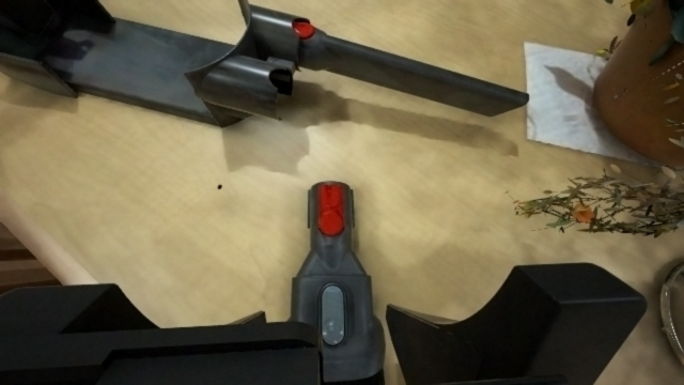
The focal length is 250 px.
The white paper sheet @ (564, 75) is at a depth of 29.7 centimeters.
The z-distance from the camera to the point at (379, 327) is 17.8 centimeters.
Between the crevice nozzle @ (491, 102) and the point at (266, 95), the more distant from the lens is the crevice nozzle @ (491, 102).
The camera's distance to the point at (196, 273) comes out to 20.8 centimeters.
